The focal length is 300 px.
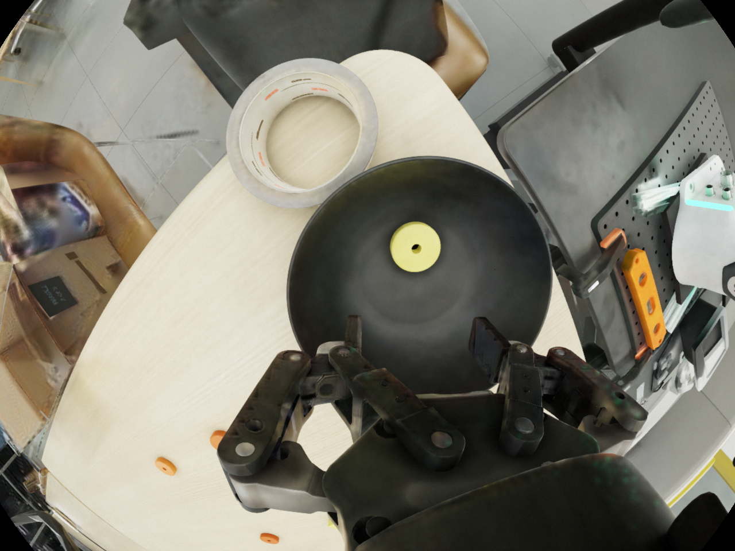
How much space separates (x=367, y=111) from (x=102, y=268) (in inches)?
23.54

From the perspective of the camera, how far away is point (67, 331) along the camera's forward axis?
0.971 feet

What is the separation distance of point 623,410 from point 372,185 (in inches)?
6.82

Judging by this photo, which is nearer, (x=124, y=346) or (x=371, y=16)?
(x=124, y=346)

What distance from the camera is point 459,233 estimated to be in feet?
0.730

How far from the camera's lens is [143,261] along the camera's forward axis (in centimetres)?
22.8

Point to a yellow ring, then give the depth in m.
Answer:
(426,251), 0.215 m

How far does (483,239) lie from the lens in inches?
8.55

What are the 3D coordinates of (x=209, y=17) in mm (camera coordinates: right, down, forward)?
(-190, -311, 226)

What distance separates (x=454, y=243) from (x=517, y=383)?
152 mm

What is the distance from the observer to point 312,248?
186 millimetres

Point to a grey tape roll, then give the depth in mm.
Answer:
(256, 173), 168 mm

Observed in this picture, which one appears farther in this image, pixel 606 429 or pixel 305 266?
pixel 305 266

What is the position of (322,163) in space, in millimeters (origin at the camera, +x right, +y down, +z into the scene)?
(-33, -83, 209)

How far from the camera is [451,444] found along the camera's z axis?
2.51 inches

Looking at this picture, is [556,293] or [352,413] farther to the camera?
[556,293]

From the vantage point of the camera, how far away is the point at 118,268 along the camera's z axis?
468 mm

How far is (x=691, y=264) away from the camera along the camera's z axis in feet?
0.713

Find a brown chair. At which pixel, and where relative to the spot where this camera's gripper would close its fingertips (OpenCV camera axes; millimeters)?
(67, 145), offset (-693, -318, 203)

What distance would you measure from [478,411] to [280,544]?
620 millimetres

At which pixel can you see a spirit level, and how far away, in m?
(654, 319), 0.286 m
